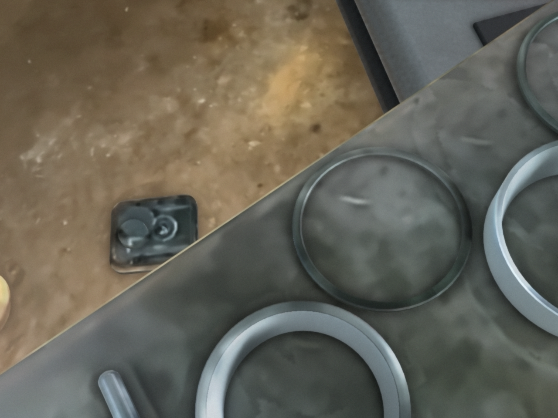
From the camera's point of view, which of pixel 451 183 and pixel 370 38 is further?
pixel 370 38

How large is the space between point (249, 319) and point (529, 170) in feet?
0.42

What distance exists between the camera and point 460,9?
0.96m

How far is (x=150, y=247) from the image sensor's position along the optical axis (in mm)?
1020

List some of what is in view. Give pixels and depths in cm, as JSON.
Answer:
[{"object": "metal bearing ring", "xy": [210, 405], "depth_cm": 21.4}, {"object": "grey-green curved tube", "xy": [524, 47], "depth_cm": 28.2}, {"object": "wide metal ring", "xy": [542, 160], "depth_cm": 24.6}, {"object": "thin dark ring", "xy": [429, 167], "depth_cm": 25.9}]

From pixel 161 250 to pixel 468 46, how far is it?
1.944 feet

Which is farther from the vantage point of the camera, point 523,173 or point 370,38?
point 370,38

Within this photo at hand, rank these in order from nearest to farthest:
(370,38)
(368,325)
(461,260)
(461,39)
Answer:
1. (368,325)
2. (461,260)
3. (461,39)
4. (370,38)

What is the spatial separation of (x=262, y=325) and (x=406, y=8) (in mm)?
857

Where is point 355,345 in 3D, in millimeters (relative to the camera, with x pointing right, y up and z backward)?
(29, -51, -228)

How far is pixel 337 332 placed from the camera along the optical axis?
9.05 inches

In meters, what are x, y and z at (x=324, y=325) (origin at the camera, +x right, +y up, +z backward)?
(0.018, -0.045, -0.230)

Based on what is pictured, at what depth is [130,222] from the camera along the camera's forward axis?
3.364 feet

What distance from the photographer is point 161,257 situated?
101.1 centimetres

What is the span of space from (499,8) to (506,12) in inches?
0.51

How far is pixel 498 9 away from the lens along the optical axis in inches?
37.70

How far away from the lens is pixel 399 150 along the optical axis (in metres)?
0.26

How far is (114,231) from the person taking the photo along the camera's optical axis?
1.04m
